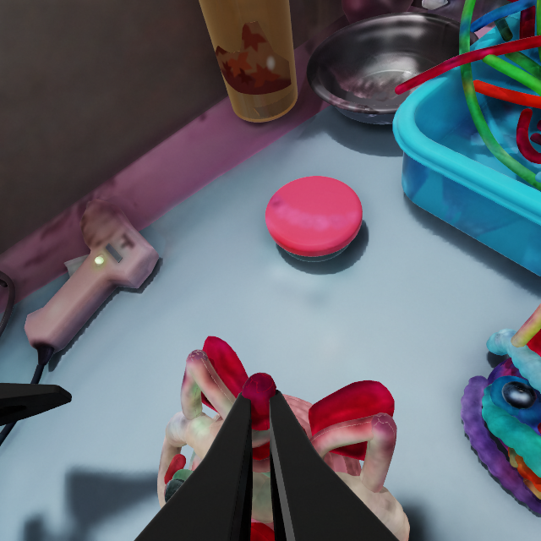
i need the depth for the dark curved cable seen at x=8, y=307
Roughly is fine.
12 inches

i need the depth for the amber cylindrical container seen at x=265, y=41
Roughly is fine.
12 inches

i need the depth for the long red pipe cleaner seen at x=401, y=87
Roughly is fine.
10 inches

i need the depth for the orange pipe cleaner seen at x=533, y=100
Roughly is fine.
9 inches

